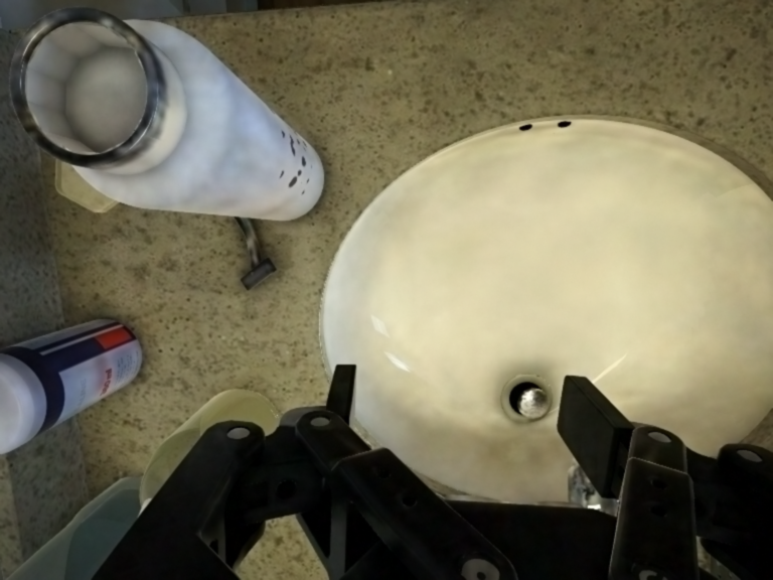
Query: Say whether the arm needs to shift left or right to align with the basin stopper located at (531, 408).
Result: right
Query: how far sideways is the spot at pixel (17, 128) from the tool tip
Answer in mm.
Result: 319 mm left
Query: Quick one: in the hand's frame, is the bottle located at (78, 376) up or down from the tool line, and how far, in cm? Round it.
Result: 7 cm down
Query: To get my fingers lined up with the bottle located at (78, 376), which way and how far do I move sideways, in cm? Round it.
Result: 24 cm left
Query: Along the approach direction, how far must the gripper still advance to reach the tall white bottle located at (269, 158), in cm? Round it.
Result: 9 cm
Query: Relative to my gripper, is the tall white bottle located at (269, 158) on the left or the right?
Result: left
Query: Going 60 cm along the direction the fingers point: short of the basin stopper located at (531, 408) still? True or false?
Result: false
